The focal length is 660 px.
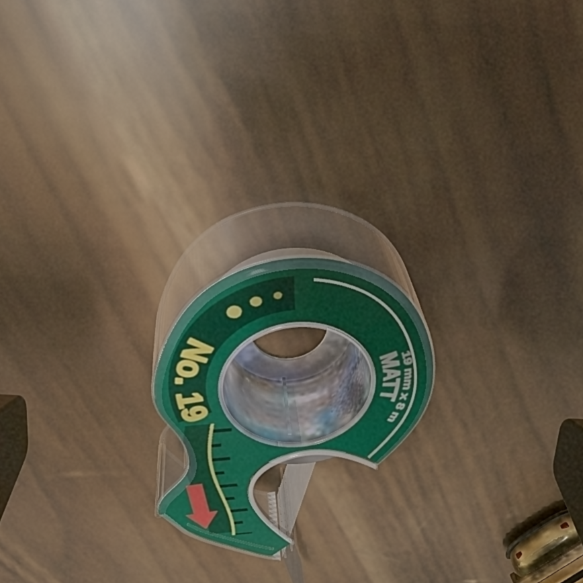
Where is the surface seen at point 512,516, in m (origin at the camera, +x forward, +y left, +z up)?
(0.189, -0.063, -0.064)

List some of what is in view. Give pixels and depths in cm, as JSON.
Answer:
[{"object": "green tape dispenser", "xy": [214, 430], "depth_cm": 13.2}]

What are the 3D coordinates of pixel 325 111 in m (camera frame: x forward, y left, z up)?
(0.124, -0.006, 0.034)

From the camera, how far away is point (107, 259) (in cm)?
13.6

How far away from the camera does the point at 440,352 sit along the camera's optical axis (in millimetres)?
156

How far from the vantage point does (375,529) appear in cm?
18.7

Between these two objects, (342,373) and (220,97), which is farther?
(342,373)

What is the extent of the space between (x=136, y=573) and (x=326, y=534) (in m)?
0.056

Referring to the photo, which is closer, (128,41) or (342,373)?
(128,41)

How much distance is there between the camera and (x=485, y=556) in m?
0.198

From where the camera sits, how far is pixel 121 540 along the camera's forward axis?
0.181 m

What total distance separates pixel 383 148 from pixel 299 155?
0.055 feet

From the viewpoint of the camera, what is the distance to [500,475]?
0.180 meters

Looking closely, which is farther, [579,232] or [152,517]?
[152,517]

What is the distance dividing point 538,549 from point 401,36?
0.142m

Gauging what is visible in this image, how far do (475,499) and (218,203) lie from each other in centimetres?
11.3

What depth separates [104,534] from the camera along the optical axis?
0.586 feet

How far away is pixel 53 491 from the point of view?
0.169 metres
